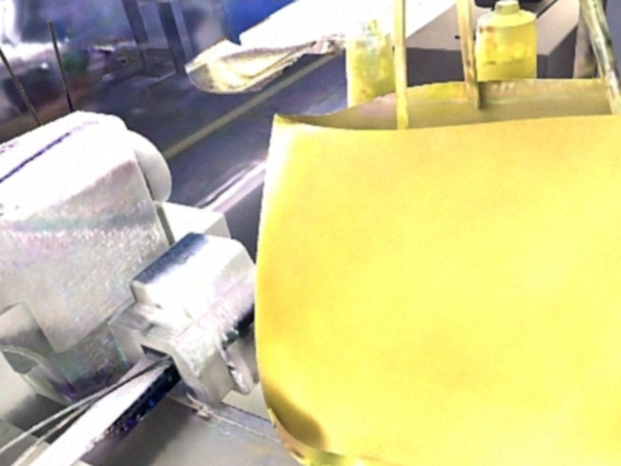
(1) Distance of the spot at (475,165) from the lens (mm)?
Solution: 442
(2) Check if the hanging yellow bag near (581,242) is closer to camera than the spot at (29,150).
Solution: yes
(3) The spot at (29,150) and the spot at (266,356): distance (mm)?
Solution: 350
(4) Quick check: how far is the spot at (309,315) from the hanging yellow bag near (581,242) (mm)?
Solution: 231
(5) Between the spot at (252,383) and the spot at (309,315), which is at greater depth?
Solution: spot at (252,383)
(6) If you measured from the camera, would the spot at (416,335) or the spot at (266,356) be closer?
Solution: spot at (416,335)
